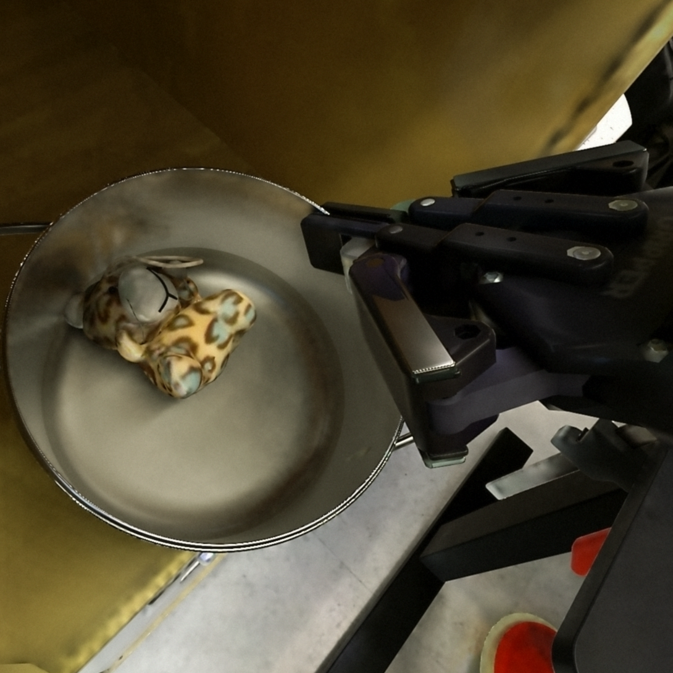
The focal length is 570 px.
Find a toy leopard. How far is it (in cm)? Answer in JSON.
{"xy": [159, 299], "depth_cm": 20.4}
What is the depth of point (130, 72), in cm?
37.1
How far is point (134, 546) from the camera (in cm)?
23.2
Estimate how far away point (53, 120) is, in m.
0.337
